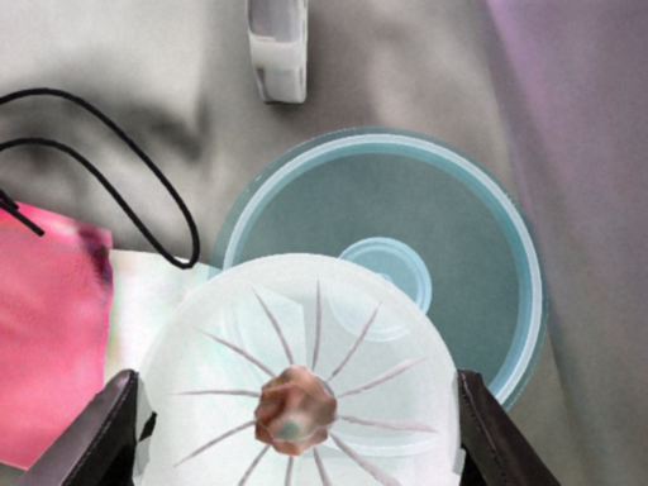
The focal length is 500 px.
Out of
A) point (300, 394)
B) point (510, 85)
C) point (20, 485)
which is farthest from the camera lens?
point (510, 85)

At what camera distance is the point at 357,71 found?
0.19 metres

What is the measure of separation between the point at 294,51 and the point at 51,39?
107 millimetres

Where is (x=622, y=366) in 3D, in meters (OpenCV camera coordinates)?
(0.080, 0.033, 0.133)

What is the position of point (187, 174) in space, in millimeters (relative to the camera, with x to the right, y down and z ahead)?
(-50, -25, 181)

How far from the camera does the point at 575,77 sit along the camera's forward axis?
134mm

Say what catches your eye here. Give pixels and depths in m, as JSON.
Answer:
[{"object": "black cord", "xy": [60, 147], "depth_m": 0.176}, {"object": "white slab", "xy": [275, 27], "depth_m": 0.133}]

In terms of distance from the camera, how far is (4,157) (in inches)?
7.15

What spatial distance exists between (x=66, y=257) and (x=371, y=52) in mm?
133

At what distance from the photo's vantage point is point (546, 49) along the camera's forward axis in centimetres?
14.6

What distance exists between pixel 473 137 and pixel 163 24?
0.411 feet

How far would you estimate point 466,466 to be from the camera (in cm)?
9.9

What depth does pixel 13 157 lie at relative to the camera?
0.596 feet

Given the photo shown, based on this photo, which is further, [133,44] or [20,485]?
[133,44]

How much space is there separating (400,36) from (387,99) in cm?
2.6

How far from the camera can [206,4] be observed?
0.19 metres

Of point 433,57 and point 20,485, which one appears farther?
point 433,57

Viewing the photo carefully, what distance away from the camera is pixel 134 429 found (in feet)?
0.33
